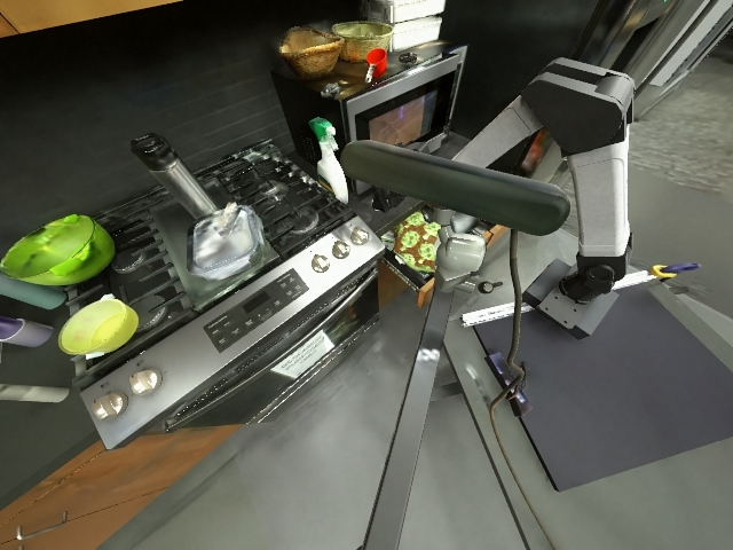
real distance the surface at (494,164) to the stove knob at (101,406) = 1427 mm
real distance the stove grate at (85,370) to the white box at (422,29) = 1332 mm
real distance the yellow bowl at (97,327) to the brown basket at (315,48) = 887 mm
